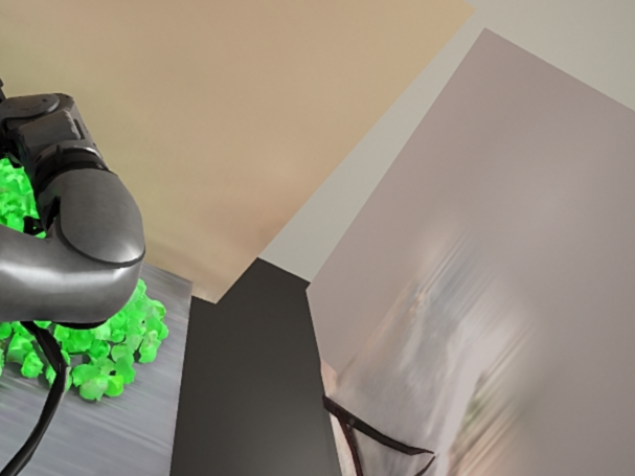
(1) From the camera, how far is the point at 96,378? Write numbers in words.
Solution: Eight hundred seventy-two millimetres
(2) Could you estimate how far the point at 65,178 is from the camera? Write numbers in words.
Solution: Five hundred one millimetres
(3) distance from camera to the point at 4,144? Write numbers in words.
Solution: Six hundred four millimetres
